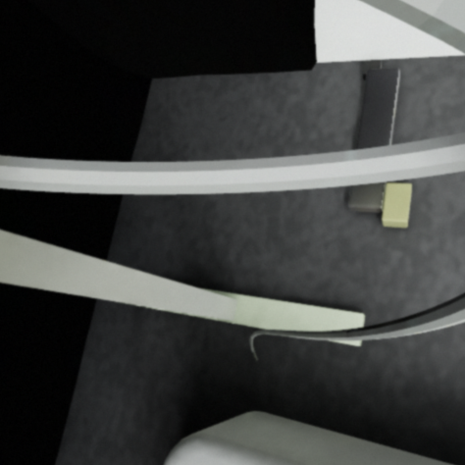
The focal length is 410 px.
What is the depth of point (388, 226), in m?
0.891
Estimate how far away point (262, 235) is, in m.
0.996
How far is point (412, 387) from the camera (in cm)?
82.1
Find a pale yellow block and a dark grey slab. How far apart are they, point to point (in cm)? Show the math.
Pale yellow block: at (400, 213), depth ~ 84.7 cm
Dark grey slab: at (376, 124), depth ~ 92.0 cm
Difference across the image ~ 21.2 cm
Depth difference = 92.0 - 84.7 = 7.3 cm
Total distance = sqrt(difference across the image**2 + depth difference**2) = sqrt(21.2**2 + 7.3**2) = 22.4 cm
